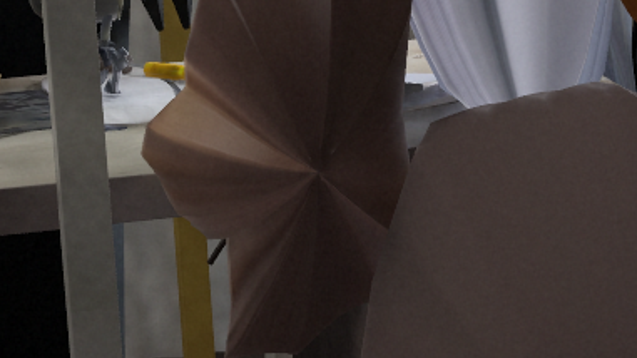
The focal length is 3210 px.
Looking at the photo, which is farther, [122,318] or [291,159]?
[122,318]

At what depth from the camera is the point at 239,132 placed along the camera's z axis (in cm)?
198.5

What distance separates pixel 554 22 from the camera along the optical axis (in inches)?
88.90

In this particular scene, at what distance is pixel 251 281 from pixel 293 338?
0.062m

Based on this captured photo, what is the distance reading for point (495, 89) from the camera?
90.56 inches

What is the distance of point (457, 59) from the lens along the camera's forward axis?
2.330 meters

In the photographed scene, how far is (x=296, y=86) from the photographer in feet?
6.445

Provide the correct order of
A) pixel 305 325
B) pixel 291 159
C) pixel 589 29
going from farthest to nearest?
pixel 589 29
pixel 305 325
pixel 291 159

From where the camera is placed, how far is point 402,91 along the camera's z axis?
6.615 feet

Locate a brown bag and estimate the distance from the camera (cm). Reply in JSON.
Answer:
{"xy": [326, 161], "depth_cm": 196.3}

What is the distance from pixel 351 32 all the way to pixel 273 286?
174 millimetres

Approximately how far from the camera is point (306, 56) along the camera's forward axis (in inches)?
77.58

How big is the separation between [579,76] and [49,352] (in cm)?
78.9

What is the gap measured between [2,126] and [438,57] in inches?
13.13

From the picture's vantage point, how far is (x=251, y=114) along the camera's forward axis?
1.975 m

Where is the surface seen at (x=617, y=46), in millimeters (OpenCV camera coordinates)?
(241, -107, 2591)

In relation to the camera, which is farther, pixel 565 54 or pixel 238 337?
pixel 565 54

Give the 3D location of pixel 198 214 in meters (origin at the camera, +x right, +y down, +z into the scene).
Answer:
(-0.076, 0.023, 2.025)
